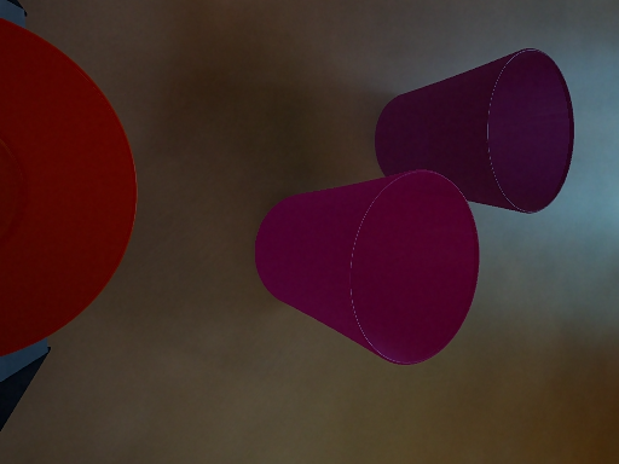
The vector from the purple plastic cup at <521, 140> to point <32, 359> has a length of 267 mm.
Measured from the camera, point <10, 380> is 131 mm away.
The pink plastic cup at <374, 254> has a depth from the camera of 283 mm.
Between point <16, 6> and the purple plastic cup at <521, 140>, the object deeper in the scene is the purple plastic cup at <521, 140>.
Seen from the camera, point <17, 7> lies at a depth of 136 mm.
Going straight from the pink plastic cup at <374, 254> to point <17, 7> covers 195 mm.
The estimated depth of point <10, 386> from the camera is 131 mm.
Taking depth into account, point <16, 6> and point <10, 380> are 92 mm apart.
